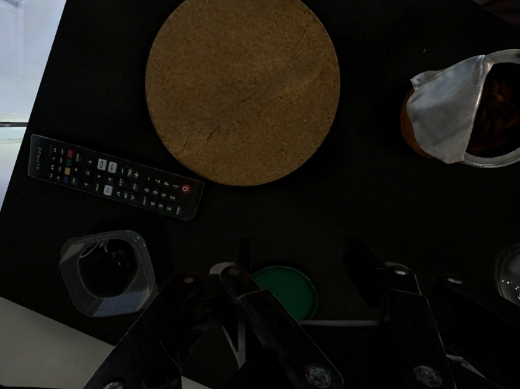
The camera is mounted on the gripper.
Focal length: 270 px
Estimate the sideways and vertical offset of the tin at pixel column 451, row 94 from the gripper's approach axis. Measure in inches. right: 4.6 inches, up: 3.8 inches
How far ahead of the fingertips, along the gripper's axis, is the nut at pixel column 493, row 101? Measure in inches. 3.1 inches
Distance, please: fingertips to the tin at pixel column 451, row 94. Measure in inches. 6.2 inches
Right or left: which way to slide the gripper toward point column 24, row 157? left
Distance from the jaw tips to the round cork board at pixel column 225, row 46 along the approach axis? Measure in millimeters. 113 millimeters
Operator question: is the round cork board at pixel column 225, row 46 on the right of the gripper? nope
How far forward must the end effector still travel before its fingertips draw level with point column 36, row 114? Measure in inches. 5.0 inches
